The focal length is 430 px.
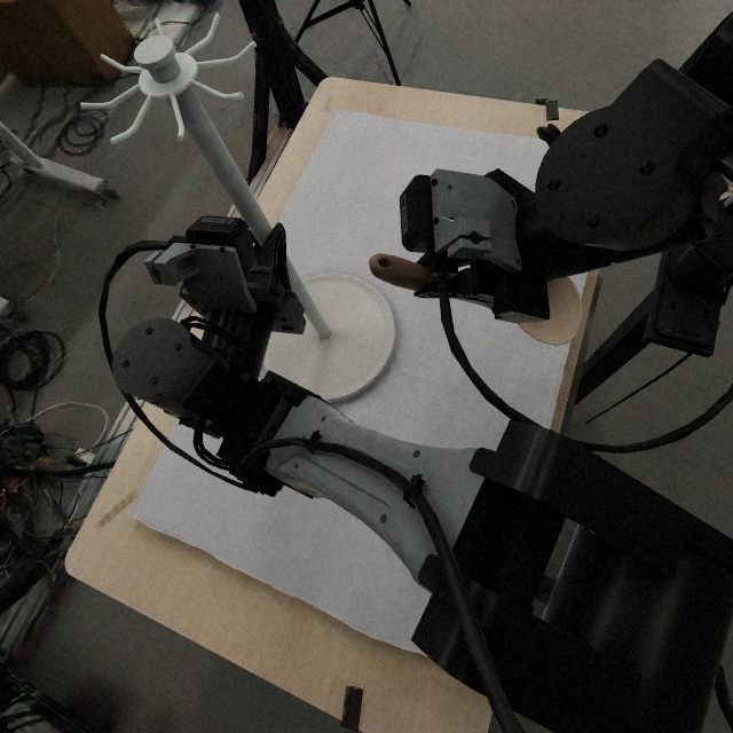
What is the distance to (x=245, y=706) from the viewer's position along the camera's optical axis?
3.482 ft

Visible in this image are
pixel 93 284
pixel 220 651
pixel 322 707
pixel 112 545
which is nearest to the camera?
pixel 322 707

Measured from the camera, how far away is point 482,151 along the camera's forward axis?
743 millimetres

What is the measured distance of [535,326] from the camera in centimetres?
51.7

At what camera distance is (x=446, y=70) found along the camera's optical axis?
1.72 meters

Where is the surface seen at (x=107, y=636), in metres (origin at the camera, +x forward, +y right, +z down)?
(1.160, -0.699, 0.726)

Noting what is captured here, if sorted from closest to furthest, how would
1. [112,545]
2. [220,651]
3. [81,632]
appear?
[220,651], [112,545], [81,632]

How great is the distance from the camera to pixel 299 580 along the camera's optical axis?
54.7cm

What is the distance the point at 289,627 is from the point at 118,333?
1.29 m

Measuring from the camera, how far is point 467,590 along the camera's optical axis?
149 mm

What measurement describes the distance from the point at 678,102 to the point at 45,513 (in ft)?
5.48

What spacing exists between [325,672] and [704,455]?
43.56 inches

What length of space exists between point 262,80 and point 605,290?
1332 millimetres

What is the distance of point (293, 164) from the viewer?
2.691 feet

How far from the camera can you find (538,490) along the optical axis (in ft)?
0.51

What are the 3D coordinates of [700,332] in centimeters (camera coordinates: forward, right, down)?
(56.3, 43.6, -4.4)

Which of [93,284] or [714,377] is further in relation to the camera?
[93,284]

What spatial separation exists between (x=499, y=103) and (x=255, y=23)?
3.376ft

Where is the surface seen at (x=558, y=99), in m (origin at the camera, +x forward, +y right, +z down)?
(1.588, 0.707, -0.986)

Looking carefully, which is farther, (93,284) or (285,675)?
(93,284)

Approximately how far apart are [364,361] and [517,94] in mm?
1534

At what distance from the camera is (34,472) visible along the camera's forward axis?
4.326 ft

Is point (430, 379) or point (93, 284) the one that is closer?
point (430, 379)
